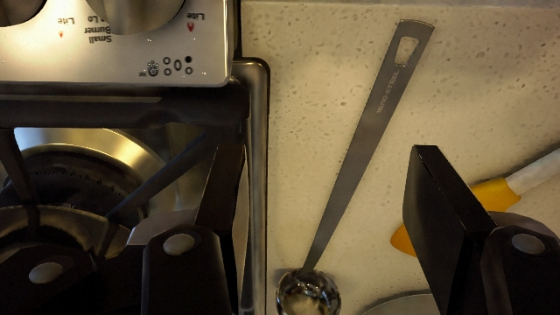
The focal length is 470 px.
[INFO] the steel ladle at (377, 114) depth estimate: 12.3 inches
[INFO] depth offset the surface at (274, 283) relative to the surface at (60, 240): 6.9 inches
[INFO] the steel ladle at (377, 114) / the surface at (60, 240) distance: 8.4 inches
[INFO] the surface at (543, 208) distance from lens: 15.1 inches
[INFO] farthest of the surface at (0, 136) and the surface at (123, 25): The surface at (0, 136)
